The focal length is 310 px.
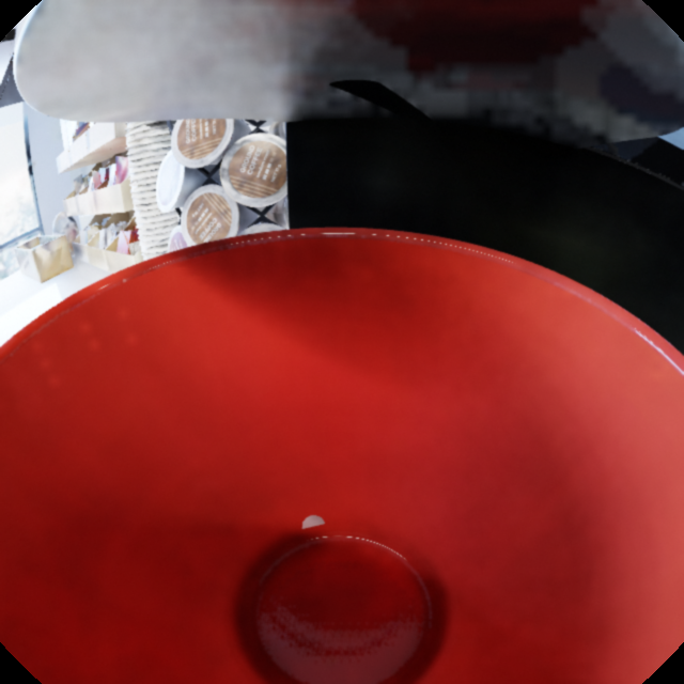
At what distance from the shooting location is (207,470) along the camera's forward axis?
0.208ft

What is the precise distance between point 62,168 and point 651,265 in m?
1.04

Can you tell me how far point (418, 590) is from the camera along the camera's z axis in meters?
0.08

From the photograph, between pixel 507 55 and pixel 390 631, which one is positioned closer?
pixel 507 55

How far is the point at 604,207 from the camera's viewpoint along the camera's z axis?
7.8 cm

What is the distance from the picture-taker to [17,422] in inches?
0.94

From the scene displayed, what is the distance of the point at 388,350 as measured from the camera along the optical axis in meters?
0.06

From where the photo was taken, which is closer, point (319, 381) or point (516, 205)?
point (319, 381)

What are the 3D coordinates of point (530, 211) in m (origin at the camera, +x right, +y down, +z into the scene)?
(0.069, -0.048, 0.093)

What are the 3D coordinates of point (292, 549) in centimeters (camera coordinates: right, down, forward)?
(-1.8, 7.7, 9.7)

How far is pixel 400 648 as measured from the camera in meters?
0.07

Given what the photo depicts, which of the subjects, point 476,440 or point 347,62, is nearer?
point 347,62

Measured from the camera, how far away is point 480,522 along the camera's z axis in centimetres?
6.3

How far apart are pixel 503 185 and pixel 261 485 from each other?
0.13 meters

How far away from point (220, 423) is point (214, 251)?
3.6 cm

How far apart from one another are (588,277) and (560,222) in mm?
24

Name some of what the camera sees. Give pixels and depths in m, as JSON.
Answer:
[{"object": "coffee pod", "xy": [250, 177], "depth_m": 0.175}]

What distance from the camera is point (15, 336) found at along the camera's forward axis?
25mm
